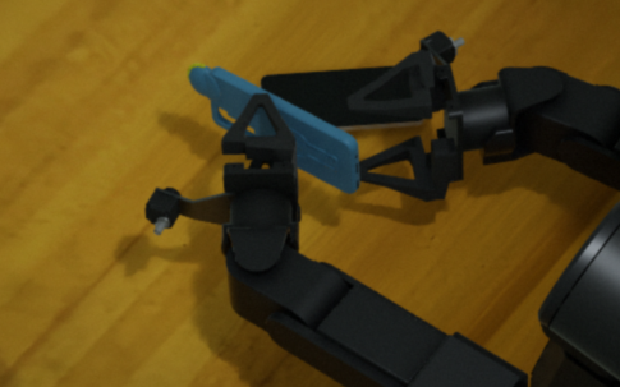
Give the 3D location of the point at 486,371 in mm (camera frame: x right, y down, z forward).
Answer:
(154, 155, 2955)

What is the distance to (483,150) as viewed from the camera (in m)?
3.164

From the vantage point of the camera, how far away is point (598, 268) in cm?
257.4

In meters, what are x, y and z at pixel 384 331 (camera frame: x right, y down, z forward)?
(0.066, 0.122, 2.998)

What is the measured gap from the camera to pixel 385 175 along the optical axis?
3.201m

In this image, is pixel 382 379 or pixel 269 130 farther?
pixel 269 130

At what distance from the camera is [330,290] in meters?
3.028

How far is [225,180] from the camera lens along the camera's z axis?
308.7cm

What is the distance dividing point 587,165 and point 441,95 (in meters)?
0.151

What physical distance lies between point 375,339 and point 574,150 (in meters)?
0.290

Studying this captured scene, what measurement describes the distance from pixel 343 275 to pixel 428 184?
193 millimetres

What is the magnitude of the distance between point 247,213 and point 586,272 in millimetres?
574

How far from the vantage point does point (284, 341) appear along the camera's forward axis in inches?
119.42

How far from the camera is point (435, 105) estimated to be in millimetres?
3170

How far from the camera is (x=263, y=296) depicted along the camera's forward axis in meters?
3.025

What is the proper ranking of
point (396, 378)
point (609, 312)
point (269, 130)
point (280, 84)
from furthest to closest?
point (280, 84), point (269, 130), point (396, 378), point (609, 312)

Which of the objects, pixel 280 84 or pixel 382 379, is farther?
pixel 280 84

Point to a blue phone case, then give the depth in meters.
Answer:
(226, 88), 3.171 meters
